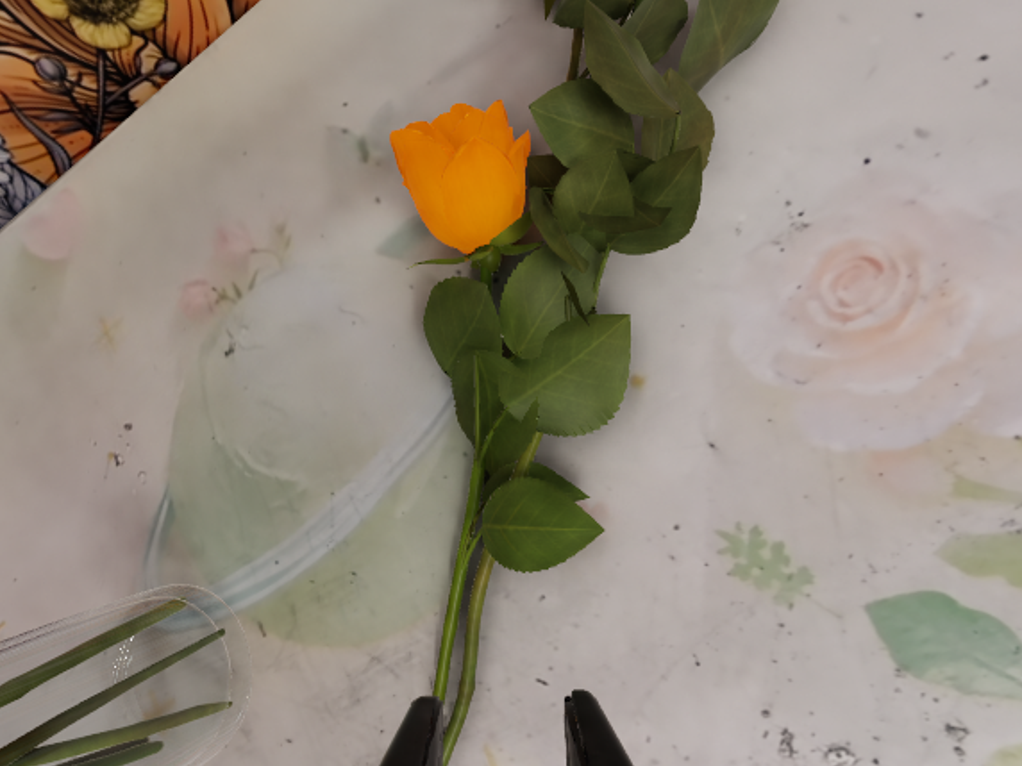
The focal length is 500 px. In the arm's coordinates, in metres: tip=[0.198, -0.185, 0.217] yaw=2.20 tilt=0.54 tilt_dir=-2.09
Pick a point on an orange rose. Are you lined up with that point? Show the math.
Orange rose: at (495, 391)
Where the gripper would land: (575, 571)
Gap right in the image: about -0.027 m
Gap up in the image: about 0.075 m
Image right, in the arm's axes = (cos(yaw), sin(yaw)) = (cos(2.20), sin(2.20)) = (-0.589, 0.808)
Image up, in the arm's axes = (-sin(yaw), cos(yaw)) = (-0.808, -0.589)
Move = gap right * image right + gap up * image up = -0.027 * (-0.589, 0.808) + 0.075 * (-0.808, -0.589) = (-0.045, -0.066) m
Goal = tip + move = (0.198, -0.185) + (-0.045, -0.066) = (0.153, -0.251) m
Distance to move = sqrt((-0.045)^2 + (-0.066)^2) = 0.080 m
Lined up (within 0.02 m)? 0.080 >= 0.02, so no
